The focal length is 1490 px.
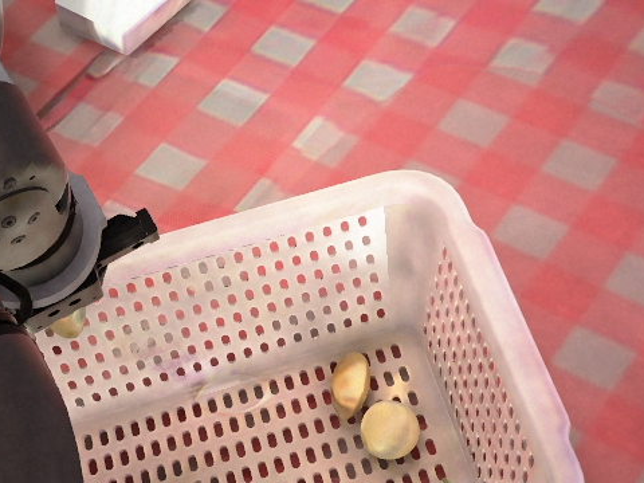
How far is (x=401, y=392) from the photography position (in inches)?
31.47

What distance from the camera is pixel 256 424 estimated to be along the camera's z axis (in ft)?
2.62

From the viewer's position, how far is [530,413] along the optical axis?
2.229 feet

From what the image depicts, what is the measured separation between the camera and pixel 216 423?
805mm

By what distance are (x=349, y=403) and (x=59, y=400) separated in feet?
1.03

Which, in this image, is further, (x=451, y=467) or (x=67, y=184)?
(x=451, y=467)

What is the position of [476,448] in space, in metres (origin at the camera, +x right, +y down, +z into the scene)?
(0.078, 0.104, 0.751)

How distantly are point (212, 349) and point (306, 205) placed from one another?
9.9 centimetres

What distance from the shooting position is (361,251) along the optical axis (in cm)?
79.4

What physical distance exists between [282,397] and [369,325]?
0.06 meters

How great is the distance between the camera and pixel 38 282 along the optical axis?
60.1 centimetres

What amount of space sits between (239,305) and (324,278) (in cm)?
4.7

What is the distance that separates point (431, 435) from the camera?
78.0 centimetres

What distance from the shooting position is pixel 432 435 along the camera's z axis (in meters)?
0.78

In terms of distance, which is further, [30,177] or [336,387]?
[336,387]

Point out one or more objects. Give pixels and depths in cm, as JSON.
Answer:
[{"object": "perforated plastic basket", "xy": [409, 208], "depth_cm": 78.0}]

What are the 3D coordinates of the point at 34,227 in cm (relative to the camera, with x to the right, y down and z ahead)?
(-10.6, -0.5, 54.8)

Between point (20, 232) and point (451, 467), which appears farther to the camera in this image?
point (451, 467)
